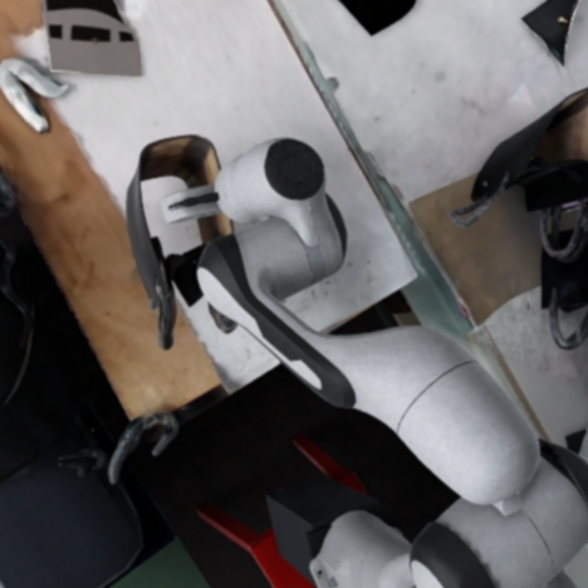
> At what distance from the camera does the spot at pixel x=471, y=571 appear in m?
0.60 metres.
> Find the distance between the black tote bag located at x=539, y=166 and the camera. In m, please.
1.21 metres.
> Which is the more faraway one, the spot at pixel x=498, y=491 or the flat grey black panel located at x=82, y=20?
The flat grey black panel located at x=82, y=20.
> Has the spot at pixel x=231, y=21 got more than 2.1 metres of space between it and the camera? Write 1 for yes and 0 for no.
0
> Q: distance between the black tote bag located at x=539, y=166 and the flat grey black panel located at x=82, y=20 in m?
0.87 metres.
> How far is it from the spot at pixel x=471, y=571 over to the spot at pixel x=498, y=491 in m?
0.08 metres.
